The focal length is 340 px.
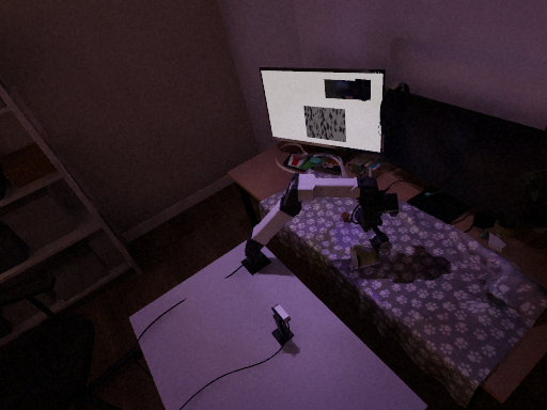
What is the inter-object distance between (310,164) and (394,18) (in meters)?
0.77

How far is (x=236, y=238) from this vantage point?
2.62m

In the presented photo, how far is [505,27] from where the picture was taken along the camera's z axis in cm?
101.8

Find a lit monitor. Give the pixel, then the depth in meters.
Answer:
[327, 121], 1.631 meters

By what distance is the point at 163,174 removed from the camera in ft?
9.06

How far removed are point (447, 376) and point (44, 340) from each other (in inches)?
70.38

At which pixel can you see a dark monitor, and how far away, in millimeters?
(459, 144), 1200 millimeters

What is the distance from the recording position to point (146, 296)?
2.39 m

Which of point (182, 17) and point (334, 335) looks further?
point (182, 17)

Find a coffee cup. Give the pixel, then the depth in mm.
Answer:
(368, 257), 1244 mm

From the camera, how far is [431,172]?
4.493 ft

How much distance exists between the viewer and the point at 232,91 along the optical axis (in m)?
2.76

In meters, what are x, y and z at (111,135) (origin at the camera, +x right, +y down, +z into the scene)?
(-1.133, -0.490, 2.400)

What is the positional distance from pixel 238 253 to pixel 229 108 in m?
1.69

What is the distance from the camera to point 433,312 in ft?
3.65

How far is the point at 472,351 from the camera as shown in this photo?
3.286 feet

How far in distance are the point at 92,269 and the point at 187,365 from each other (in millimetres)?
1564

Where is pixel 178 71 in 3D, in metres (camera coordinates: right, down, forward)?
(-0.677, -0.960, 2.455)

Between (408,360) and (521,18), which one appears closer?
(521,18)

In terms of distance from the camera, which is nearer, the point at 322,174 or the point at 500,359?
the point at 500,359
